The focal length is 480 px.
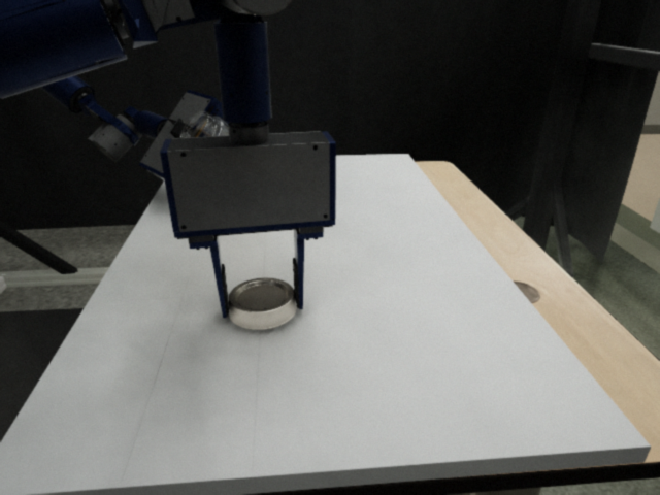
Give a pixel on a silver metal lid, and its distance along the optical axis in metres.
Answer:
(249, 299), 0.519 metres

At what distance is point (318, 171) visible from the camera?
44.9cm

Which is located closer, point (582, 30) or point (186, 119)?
point (186, 119)

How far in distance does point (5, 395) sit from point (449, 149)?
5.021ft

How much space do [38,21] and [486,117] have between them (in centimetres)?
170.0

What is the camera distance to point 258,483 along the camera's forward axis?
0.354 meters

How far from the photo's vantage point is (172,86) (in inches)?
63.45

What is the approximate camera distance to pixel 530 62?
1.700 m

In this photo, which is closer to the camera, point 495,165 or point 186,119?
point 186,119

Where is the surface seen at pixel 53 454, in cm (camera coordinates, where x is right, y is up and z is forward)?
(-21.1, -15.7, 36.8)

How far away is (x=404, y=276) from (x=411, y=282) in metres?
0.014

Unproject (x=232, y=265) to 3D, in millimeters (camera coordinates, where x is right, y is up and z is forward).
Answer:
(-127, -23, 629)

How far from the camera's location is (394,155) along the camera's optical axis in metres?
1.073

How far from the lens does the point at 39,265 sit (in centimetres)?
185.0

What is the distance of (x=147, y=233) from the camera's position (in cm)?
71.4

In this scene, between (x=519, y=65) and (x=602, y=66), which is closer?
(x=602, y=66)

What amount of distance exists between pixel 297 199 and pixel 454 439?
24.7cm

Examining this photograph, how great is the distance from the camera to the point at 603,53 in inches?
56.44
